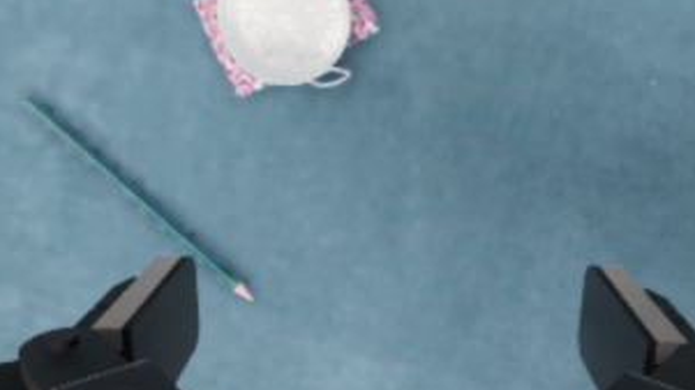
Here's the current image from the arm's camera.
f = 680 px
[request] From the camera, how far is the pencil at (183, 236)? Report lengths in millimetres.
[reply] Estimated at 400 millimetres.
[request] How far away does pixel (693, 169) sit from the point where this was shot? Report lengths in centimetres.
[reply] Maybe 37.2 centimetres.
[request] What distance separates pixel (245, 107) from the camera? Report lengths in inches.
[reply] 15.0 inches, roughly.
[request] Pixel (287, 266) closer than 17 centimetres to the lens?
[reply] No
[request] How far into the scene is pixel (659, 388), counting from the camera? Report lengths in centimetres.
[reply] Somewhere near 8.4 centimetres.
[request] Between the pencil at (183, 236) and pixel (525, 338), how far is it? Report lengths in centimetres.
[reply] 21.4 centimetres
